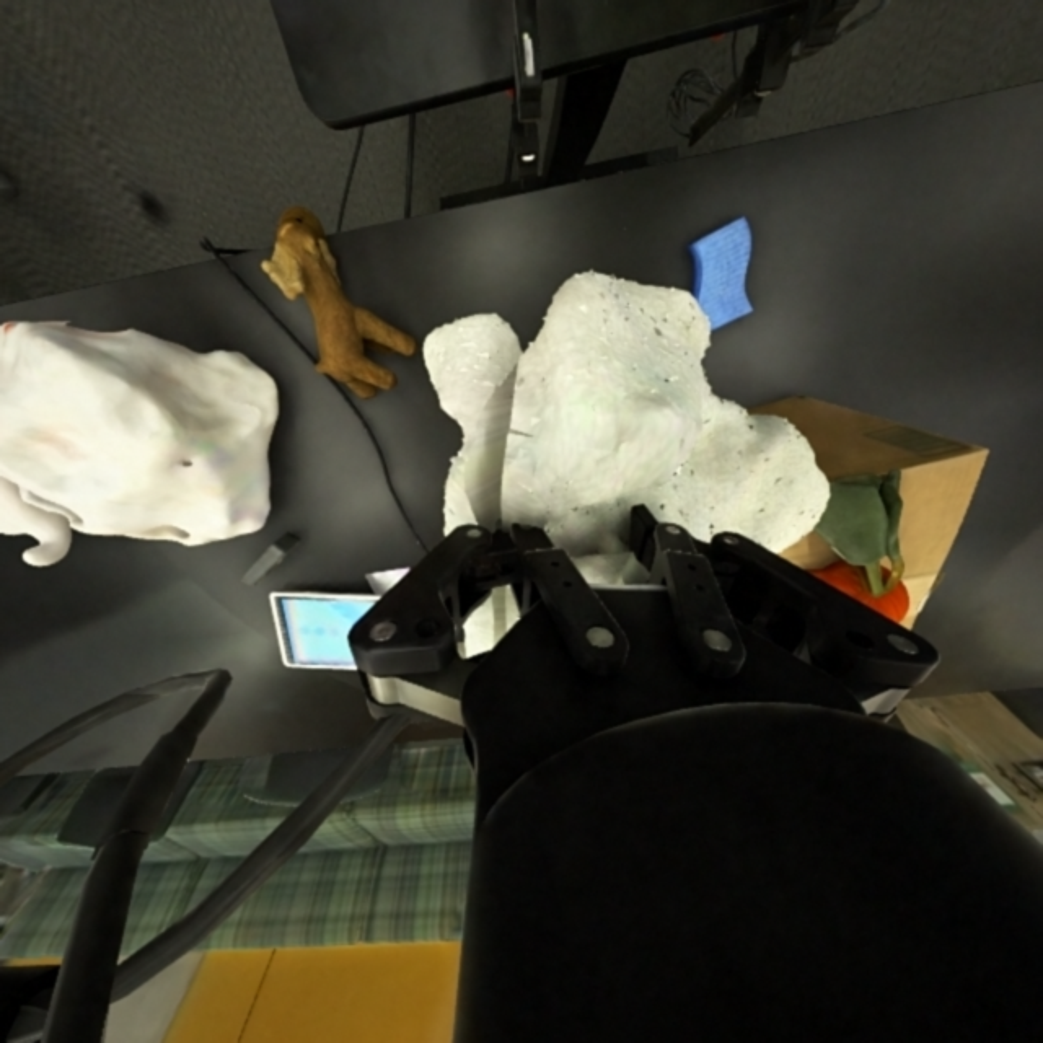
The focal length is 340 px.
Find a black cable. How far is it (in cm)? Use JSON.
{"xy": [238, 279], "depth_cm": 45.7}
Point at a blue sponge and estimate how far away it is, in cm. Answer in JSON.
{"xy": [724, 300], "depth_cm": 46.4}
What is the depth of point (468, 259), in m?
0.461
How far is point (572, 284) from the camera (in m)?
0.127
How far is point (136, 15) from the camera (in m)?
0.808
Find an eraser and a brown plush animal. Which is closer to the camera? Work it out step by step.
Eraser: at (268, 558), depth ≈ 65.2 cm
Brown plush animal: at (307, 255), depth ≈ 40.4 cm
Depths: 40.4 < 65.2
Closer to the camera: brown plush animal
